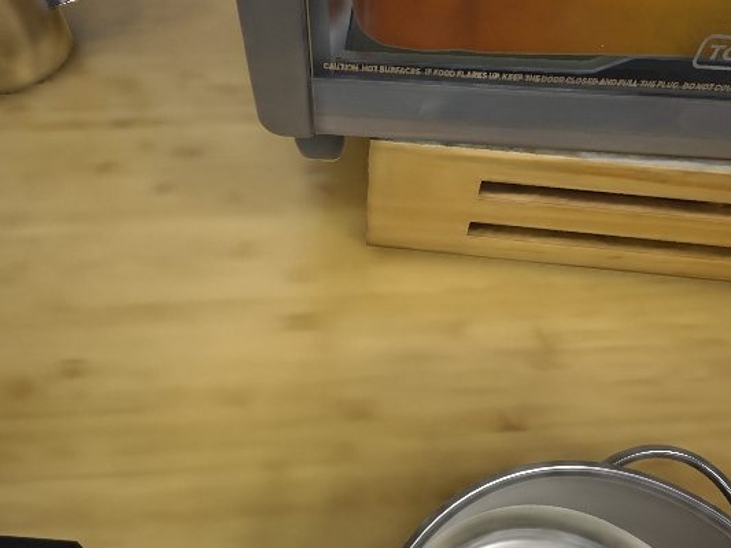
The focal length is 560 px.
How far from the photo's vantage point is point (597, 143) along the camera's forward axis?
0.192m

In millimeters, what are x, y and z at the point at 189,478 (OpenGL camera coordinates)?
(-63, -73, -200)

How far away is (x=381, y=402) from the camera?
217 millimetres

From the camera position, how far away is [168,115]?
0.989ft

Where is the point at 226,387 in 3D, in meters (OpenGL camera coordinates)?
(-0.054, -0.044, -0.219)

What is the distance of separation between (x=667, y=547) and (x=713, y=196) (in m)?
0.122

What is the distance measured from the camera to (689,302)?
0.800 feet

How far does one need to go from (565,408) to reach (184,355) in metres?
0.151

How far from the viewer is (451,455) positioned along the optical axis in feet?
0.676

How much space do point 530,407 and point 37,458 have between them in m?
0.183

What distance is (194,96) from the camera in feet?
1.017

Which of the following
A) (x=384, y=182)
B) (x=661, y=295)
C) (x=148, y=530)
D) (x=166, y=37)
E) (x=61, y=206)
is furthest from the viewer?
(x=166, y=37)

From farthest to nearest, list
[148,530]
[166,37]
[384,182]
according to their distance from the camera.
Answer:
[166,37], [384,182], [148,530]

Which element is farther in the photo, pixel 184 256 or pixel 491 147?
pixel 184 256

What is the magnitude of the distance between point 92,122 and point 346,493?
232mm

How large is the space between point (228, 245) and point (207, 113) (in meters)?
0.091

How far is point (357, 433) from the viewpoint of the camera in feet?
0.689

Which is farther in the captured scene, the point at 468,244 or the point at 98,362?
the point at 468,244

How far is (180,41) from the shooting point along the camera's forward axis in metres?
0.336

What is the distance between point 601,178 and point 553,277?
57 mm

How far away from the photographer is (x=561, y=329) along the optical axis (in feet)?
0.772

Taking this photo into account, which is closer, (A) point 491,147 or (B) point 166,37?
(A) point 491,147

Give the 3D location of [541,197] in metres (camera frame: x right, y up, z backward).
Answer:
(0.069, 0.030, -0.221)
